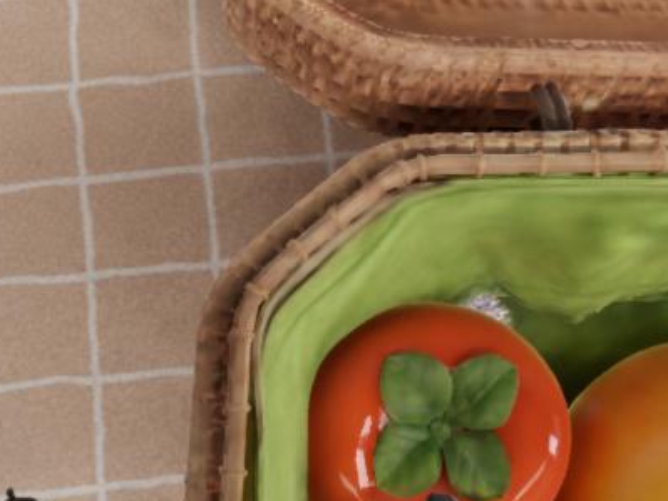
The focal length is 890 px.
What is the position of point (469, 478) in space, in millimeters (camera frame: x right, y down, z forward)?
(39, 66, 259)

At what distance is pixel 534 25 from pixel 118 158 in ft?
0.52

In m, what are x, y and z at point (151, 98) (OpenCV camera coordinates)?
(-0.072, -0.060, 0.346)

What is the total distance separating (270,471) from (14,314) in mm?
155

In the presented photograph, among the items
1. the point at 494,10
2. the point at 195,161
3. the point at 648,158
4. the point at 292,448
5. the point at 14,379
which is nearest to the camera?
the point at 648,158

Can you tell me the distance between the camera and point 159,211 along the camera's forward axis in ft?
1.10

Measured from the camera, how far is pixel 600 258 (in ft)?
0.90

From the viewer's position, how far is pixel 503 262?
289mm

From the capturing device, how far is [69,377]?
0.32 metres

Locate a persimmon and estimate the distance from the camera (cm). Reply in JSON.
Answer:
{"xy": [426, 381], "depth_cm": 25.9}

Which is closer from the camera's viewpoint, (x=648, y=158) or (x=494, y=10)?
(x=648, y=158)

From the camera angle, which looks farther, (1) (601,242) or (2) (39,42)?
(2) (39,42)

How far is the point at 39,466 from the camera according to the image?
31.0cm

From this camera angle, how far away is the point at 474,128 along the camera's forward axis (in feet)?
0.84

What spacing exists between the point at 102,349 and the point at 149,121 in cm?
9.0

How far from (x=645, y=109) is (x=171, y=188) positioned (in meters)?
0.17

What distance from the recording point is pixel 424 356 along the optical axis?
25.9 cm

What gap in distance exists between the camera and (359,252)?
22.3cm
